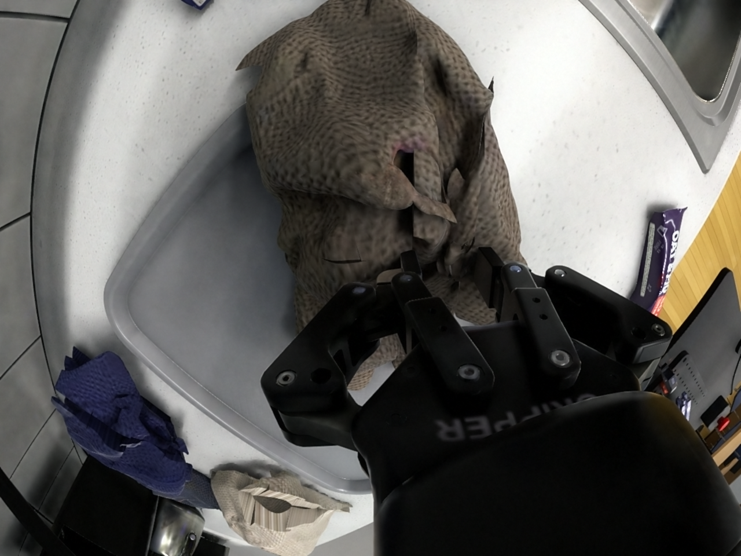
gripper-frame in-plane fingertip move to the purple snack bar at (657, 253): right 22.3 cm, down 1.0 cm
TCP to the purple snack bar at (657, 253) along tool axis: 4.1 cm
